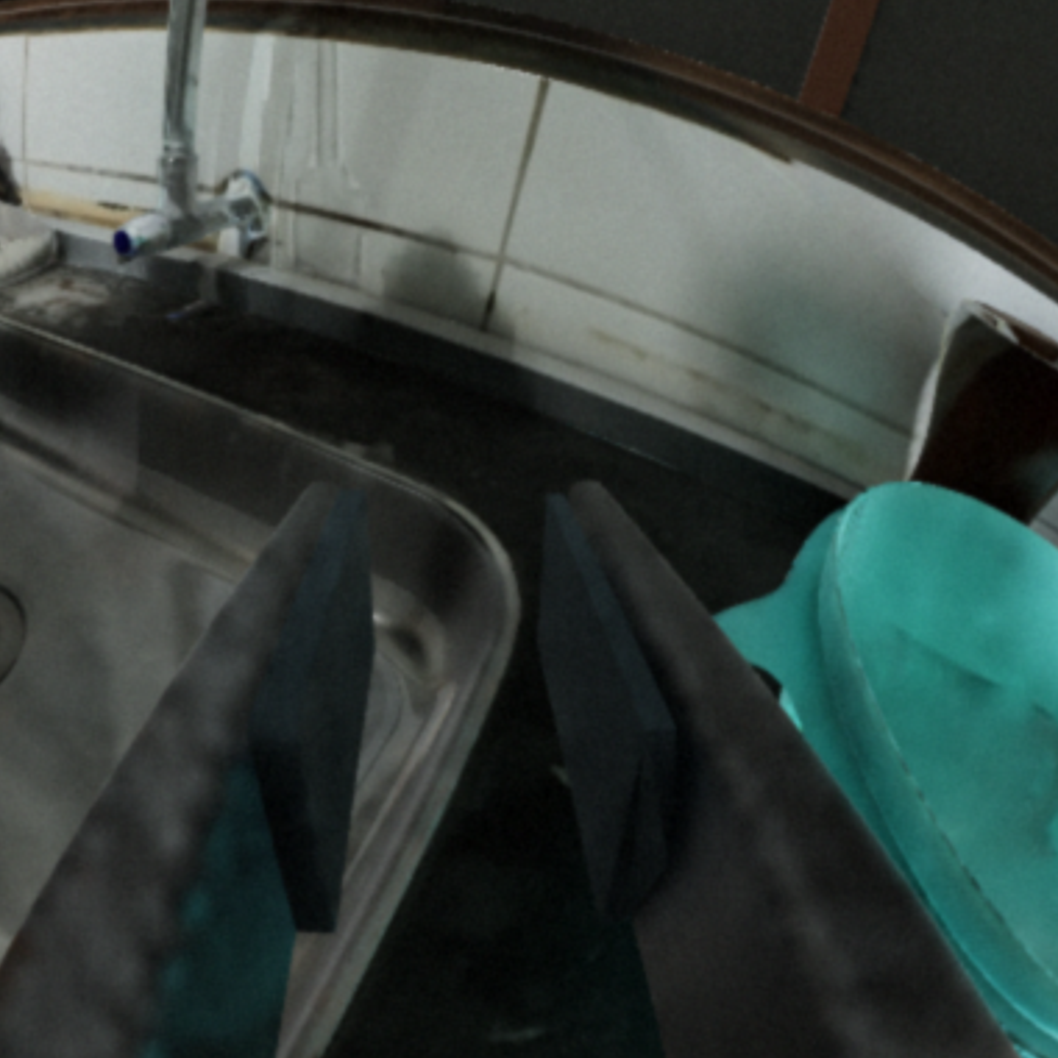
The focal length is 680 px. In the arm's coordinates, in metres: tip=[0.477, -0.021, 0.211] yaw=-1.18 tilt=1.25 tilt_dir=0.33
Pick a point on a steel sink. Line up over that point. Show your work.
Steel sink: pixel (483, 630)
Spot straight below the gripper: (351, 929)
Offset right in the picture ~ 0.050 m
Offset up in the picture ~ 0.140 m
Picture right, in the arm's axes = (cos(yaw), sin(yaw)) = (cos(-1.18), sin(-1.18)) = (0.381, -0.925)
Picture up, in the arm's axes = (-sin(yaw), cos(yaw)) = (0.925, 0.381)
Move = offset right * picture right + offset up * picture up = 0.050 * (0.381, -0.925) + 0.140 * (0.925, 0.381) = (0.149, 0.007) m
Goal = tip + move = (0.477, -0.021) + (0.149, 0.007) = (0.626, -0.014) m
Length of the move = sqrt(0.149**2 + 0.007**2) = 0.149 m
Already lined up (within 0.02 m)? 0.149 >= 0.02, so no
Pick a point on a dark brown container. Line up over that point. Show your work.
Dark brown container: pixel (987, 396)
Spot straight below the gripper: (351, 929)
Offset right in the picture ~ 0.239 m
Offset up in the picture ~ 0.150 m
Picture right, in the arm's axes = (cos(yaw), sin(yaw)) = (cos(-1.18), sin(-1.18)) = (0.381, -0.925)
Picture up, in the arm's axes = (-sin(yaw), cos(yaw)) = (0.925, 0.381)
Move = offset right * picture right + offset up * picture up = 0.239 * (0.381, -0.925) + 0.150 * (0.925, 0.381) = (0.230, -0.164) m
Goal = tip + move = (0.477, -0.021) + (0.230, -0.164) = (0.707, -0.185) m
Length of the move = sqrt(0.230**2 + (-0.164)**2) = 0.282 m
Already lined up (within 0.02 m)? 0.282 >= 0.02, so no
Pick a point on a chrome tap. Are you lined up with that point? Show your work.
Chrome tap: pixel (185, 82)
Spot straight below the gripper: (351, 929)
Offset right in the picture ~ -0.150 m
Offset up in the picture ~ 0.335 m
Picture right, in the arm's axes = (cos(yaw), sin(yaw)) = (cos(-1.18), sin(-1.18)) = (0.381, -0.925)
Picture up, in the arm's axes = (-sin(yaw), cos(yaw)) = (0.925, 0.381)
Move = offset right * picture right + offset up * picture up = -0.150 * (0.381, -0.925) + 0.335 * (0.925, 0.381) = (0.253, 0.266) m
Goal = tip + move = (0.477, -0.021) + (0.253, 0.266) = (0.730, 0.245) m
Length of the move = sqrt(0.253**2 + 0.266**2) = 0.367 m
Lined up (within 0.02 m)? 0.367 >= 0.02, so no
